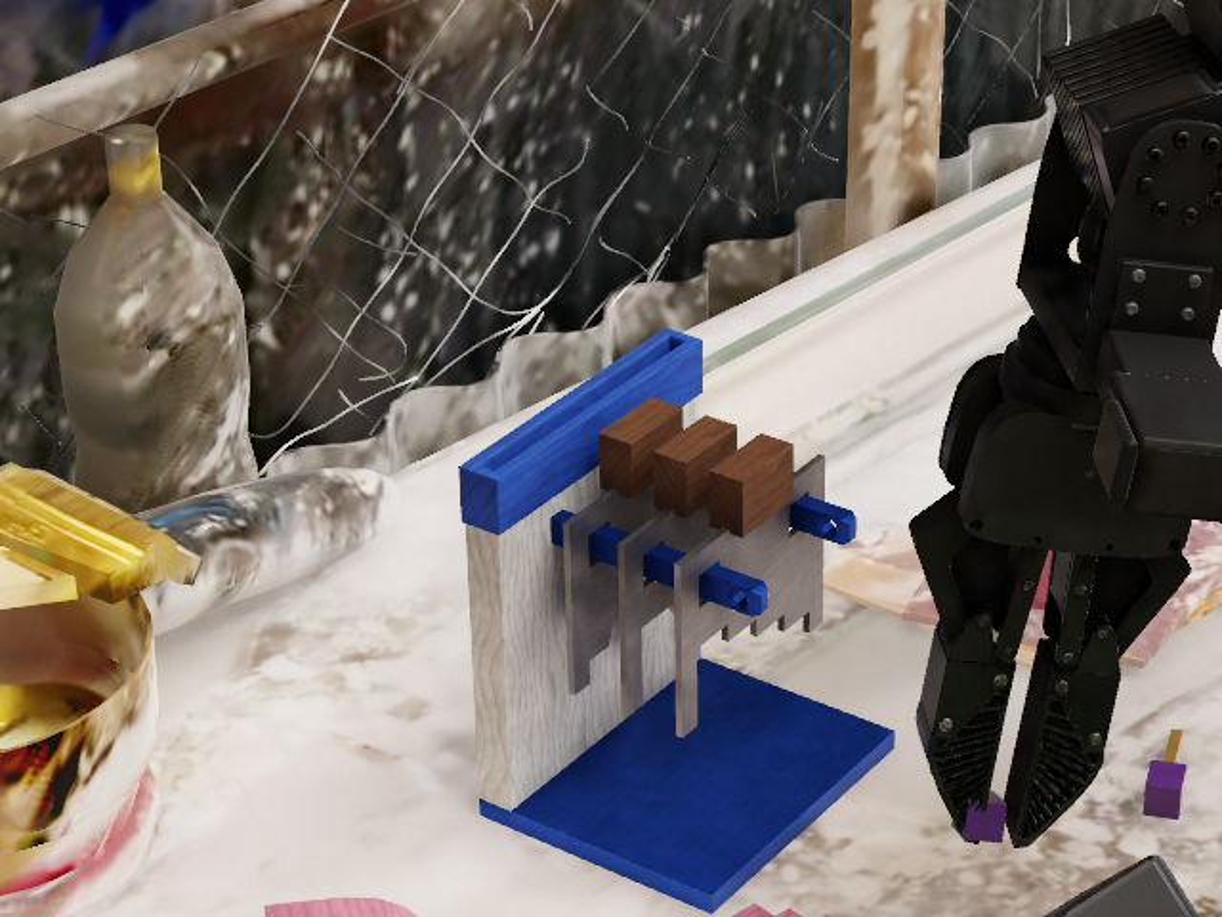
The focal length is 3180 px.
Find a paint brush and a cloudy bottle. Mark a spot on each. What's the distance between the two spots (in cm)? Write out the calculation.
Paint brush: at (44, 545), depth ≈ 123.2 cm
Cloudy bottle: at (167, 377), depth ≈ 134.9 cm
Offset across the image ≈ 7.5 cm
Depth offset = 134.9 − 123.2 = 11.7 cm
Straight-line distance = √(offset across the image² + depth offset²) = √(7.5² + 11.7²) = 13.9 cm
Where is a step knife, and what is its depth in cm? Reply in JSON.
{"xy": [753, 518], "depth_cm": 116.3}
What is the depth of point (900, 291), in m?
1.579
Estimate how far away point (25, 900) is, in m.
1.183
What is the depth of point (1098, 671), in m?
1.084
